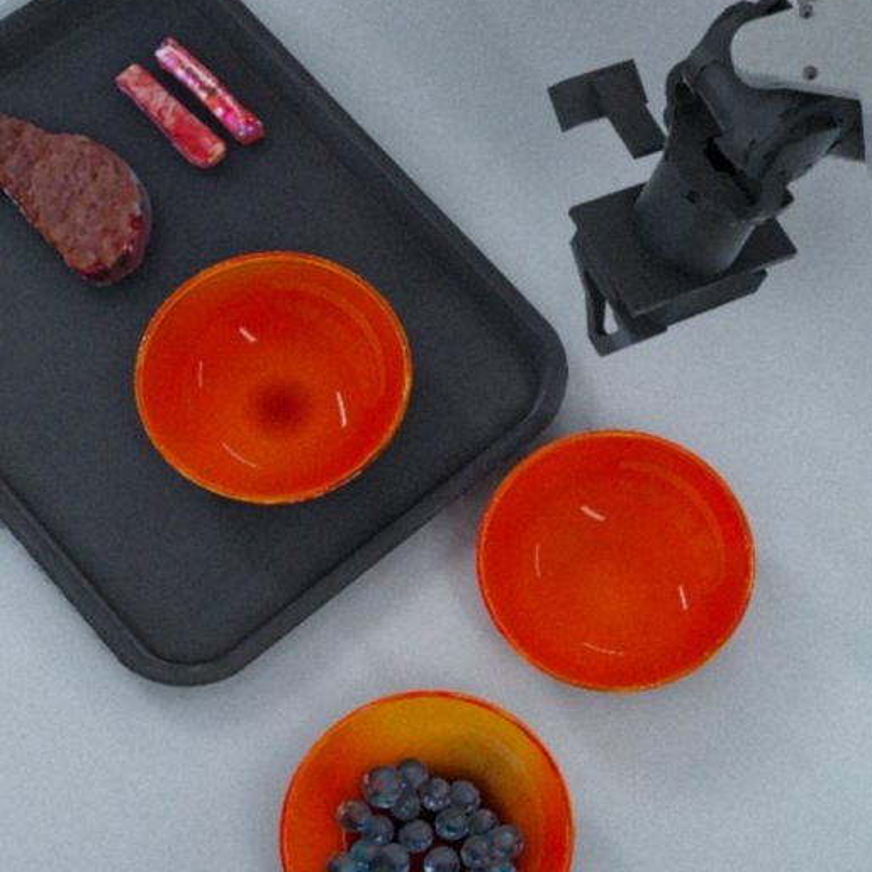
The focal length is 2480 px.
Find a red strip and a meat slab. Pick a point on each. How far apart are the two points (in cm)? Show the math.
Red strip: pixel (238, 114), depth ≈ 150.1 cm
Meat slab: pixel (102, 223), depth ≈ 146.0 cm
Difference in the image plane ≈ 10.0 cm
Depth difference = 150.1 − 146.0 = 4.1 cm
Total distance = √(difference in the image plane² + depth difference²) = √(10.0² + 4.1²) = 10.8 cm
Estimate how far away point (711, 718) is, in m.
1.385
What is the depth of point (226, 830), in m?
1.342
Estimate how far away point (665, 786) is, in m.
1.368
